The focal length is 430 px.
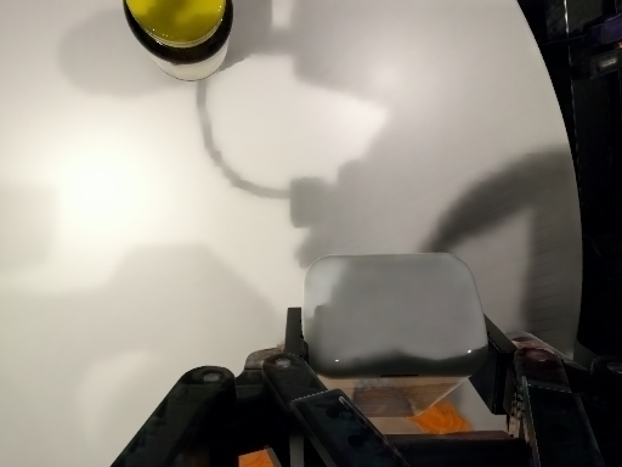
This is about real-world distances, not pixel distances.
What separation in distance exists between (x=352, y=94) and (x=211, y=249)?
0.488 ft

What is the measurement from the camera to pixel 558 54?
0.44 meters

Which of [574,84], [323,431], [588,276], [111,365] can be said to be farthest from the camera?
[588,276]

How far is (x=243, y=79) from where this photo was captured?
0.29m

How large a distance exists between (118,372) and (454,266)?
0.885 feet

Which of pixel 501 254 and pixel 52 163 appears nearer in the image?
pixel 52 163

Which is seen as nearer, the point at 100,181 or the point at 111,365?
the point at 100,181

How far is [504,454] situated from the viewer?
0.09 metres

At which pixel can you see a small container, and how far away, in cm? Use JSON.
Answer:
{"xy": [351, 307], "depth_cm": 13.3}

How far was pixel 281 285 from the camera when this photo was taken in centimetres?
32.7

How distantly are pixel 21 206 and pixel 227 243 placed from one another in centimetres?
13.2

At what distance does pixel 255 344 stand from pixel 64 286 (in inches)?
5.48

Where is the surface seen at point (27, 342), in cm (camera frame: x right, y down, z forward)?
(-19.3, 7.4, 29.5)

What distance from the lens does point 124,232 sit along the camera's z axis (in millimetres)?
294

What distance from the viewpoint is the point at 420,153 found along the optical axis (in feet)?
1.08

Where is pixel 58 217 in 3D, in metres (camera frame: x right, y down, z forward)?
(-0.164, -0.011, 0.282)

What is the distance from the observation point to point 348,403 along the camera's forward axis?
91 mm

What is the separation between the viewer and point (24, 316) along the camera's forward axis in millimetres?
291
